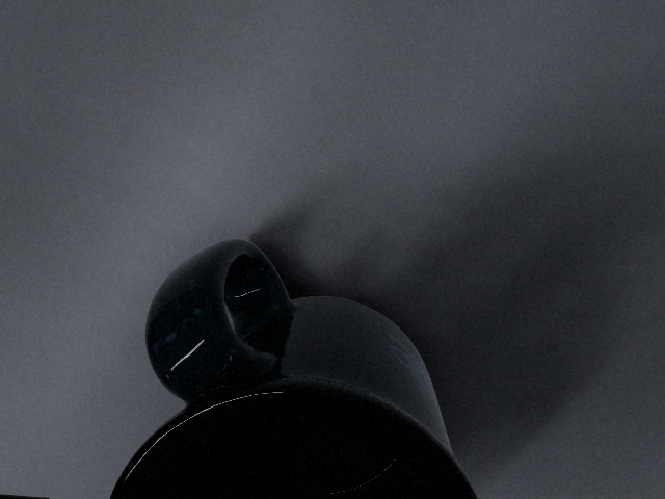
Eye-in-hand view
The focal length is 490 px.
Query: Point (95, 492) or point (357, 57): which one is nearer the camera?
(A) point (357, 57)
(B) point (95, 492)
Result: A
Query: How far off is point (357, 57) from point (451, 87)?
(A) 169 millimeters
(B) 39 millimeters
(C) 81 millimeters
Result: B
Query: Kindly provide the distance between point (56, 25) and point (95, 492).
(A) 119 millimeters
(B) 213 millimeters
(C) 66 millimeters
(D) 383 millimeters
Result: B
